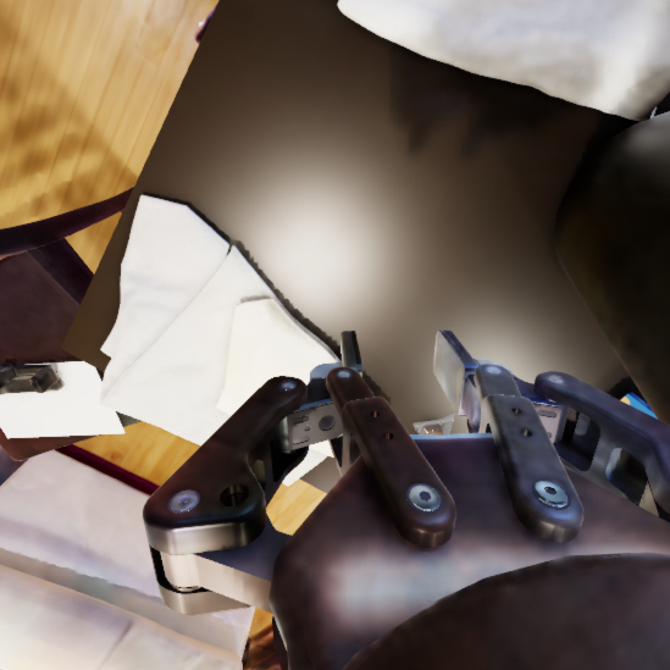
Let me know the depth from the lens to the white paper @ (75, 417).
91.2 centimeters
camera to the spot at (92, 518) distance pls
148.4 centimeters
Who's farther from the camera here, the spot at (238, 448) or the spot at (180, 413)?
the spot at (180, 413)
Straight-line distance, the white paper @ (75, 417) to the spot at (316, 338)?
79.6 centimeters
